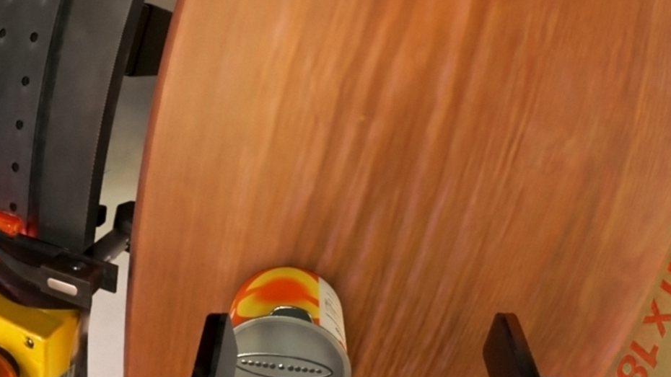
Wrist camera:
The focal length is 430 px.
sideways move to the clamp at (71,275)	left by 5.6 in
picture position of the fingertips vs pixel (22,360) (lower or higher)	higher
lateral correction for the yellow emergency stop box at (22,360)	left
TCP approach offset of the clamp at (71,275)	1.6 in
